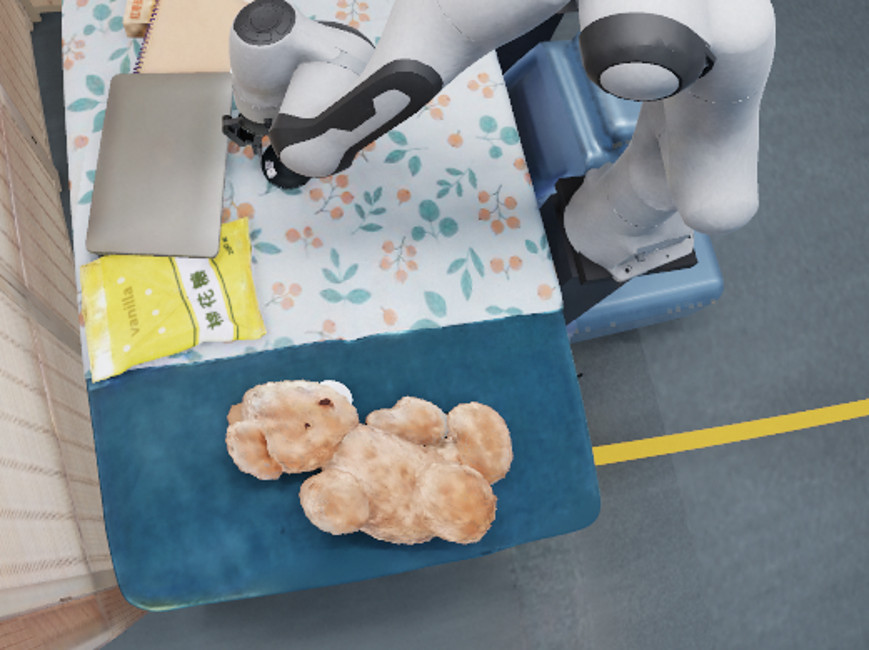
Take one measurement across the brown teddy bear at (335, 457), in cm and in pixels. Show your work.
Real span ~ 35.2 cm
Edge pixels: (225, 441), (495, 482)
Span in pixels = sqrt((495 - 225)**2 + (482 - 441)**2) = 273 px
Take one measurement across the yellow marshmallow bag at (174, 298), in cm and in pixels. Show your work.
Real span ~ 25.5 cm
Edge pixels: (85, 322), (253, 277)
Span in pixels = sqrt((253 - 85)**2 + (322 - 277)**2) = 174 px
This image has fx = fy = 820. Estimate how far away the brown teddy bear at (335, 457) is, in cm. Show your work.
Depth = focal length * real span / span in pixels = 820 * 35.2 / 273 = 105.7 cm
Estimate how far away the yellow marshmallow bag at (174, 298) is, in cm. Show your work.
Depth = focal length * real span / span in pixels = 820 * 25.5 / 174 = 120.2 cm
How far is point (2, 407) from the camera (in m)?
0.99
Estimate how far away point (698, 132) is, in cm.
79.7
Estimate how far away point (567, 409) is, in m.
1.18
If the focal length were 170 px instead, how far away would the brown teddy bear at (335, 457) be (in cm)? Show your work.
Depth = focal length * real span / span in pixels = 170 * 35.2 / 273 = 21.9 cm
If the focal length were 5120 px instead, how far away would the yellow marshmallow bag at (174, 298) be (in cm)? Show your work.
Depth = focal length * real span / span in pixels = 5120 * 25.5 / 174 = 750.3 cm
